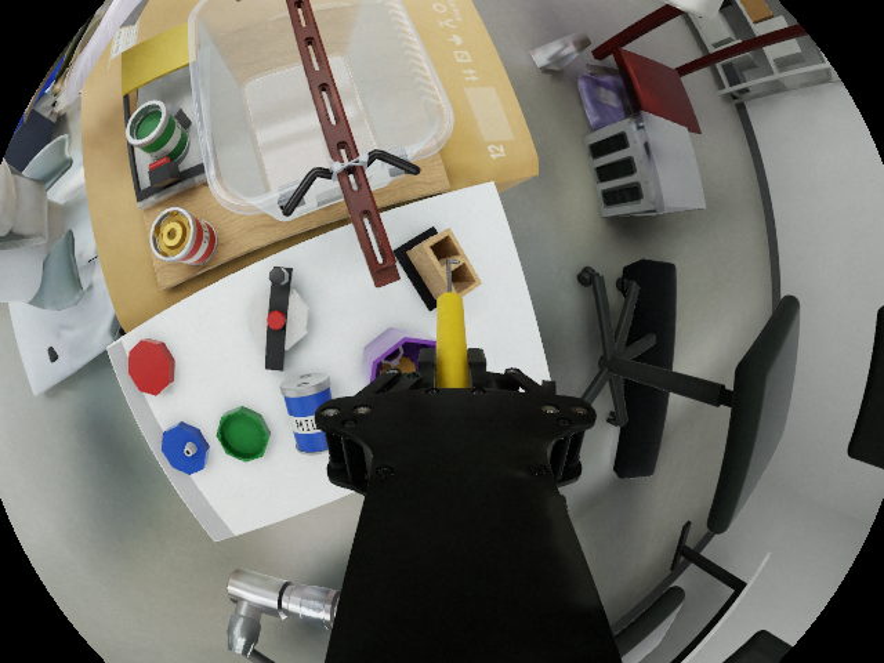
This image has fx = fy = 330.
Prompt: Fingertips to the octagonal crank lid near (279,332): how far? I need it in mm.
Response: Distance is 212 millimetres.

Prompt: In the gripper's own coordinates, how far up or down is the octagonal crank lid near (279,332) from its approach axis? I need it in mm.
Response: You'd move 24 millimetres down.

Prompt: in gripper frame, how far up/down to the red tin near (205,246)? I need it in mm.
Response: It's 70 millimetres up.

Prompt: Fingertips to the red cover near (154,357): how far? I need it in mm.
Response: Distance is 328 millimetres.

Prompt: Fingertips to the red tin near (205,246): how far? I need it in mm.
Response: Distance is 293 millimetres.

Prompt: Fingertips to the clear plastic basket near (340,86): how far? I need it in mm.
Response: Distance is 381 millimetres.

